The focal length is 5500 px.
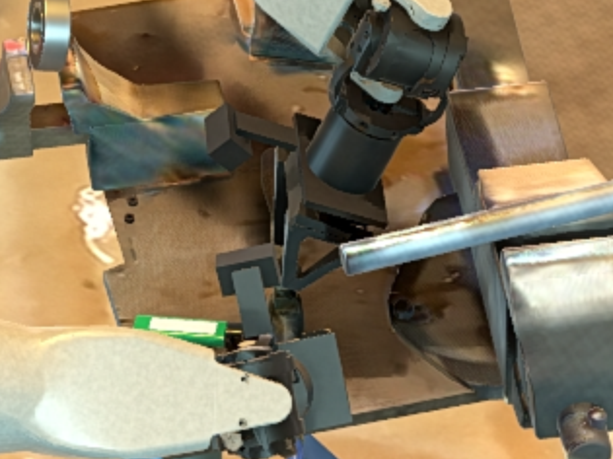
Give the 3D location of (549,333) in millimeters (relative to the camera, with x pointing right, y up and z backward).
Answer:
(173, -74, -3898)

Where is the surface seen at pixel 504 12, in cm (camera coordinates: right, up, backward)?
(15.4, 16.8, -426.1)

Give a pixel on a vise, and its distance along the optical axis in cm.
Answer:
(551, 298), 389.4 cm

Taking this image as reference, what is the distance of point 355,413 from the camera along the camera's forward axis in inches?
158.95

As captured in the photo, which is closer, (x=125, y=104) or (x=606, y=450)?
(x=606, y=450)

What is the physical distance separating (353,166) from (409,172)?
26.3 centimetres

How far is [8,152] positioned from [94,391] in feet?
1.61

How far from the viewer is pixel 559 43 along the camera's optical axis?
14.195 ft

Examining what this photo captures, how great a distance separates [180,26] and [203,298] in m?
0.30

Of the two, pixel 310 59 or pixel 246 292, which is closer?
pixel 246 292

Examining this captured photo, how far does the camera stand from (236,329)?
409.1cm

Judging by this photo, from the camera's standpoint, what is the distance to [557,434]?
3955mm

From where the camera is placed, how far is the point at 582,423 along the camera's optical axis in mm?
3920

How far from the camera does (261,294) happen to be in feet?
12.83

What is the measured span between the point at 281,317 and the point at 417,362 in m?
0.11

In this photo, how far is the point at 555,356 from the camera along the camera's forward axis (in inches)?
153.84

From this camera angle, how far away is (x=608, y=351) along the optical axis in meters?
3.91

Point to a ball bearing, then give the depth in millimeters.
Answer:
(51, 10), 4099 millimeters
